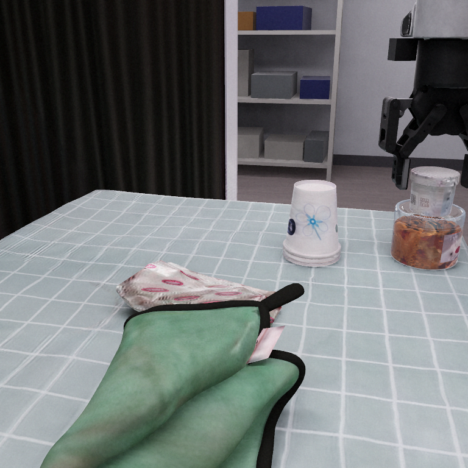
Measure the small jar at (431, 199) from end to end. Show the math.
True size ≈ 4.7 cm
Endpoints: (410, 198), (452, 201)
Apparent size = √((452 − 410)² + (201 − 198)²) = 42 px
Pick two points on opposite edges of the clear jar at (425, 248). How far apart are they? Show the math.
True size ≈ 4.9 cm
Endpoints: (423, 269), (427, 230)
Apparent size = √((427 − 423)² + (269 − 230)²) = 39 px
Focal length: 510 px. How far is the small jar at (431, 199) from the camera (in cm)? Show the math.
Depth = focal length × true size ÷ apparent size = 510 × 4.7 ÷ 42 = 57.1 cm
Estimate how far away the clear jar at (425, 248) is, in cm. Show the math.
Depth = focal length × true size ÷ apparent size = 510 × 4.9 ÷ 39 = 64.1 cm
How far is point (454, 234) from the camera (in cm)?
60.6
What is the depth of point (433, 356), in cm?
45.6
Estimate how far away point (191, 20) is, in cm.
101.8
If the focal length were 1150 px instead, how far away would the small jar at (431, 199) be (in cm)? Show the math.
Depth = focal length × true size ÷ apparent size = 1150 × 4.7 ÷ 42 = 128.7 cm
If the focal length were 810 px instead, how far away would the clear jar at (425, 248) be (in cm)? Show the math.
Depth = focal length × true size ÷ apparent size = 810 × 4.9 ÷ 39 = 101.8 cm
